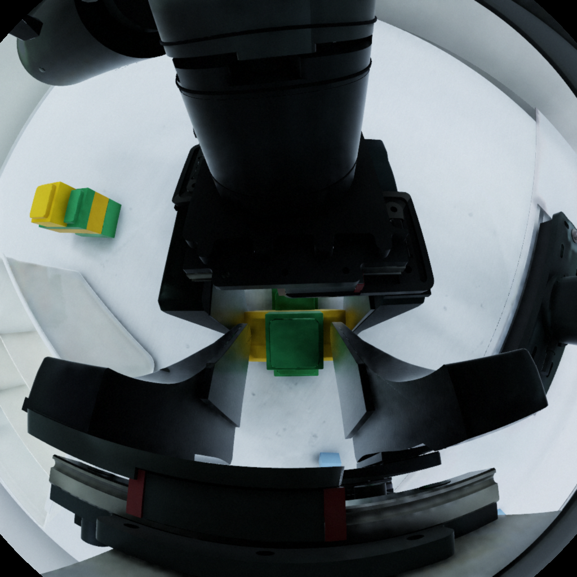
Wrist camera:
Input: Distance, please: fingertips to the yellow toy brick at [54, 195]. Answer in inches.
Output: 7.7 in
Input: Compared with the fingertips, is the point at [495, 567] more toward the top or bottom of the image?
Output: Bottom
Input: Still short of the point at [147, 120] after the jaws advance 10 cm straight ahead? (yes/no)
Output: Yes
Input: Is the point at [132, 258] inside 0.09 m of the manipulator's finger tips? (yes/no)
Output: No
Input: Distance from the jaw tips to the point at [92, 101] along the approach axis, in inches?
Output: 9.3 in
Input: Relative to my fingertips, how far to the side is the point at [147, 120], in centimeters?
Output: Left by 14.2 cm
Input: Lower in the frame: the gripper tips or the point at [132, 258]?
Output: The gripper tips
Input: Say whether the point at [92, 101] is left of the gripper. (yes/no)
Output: Yes
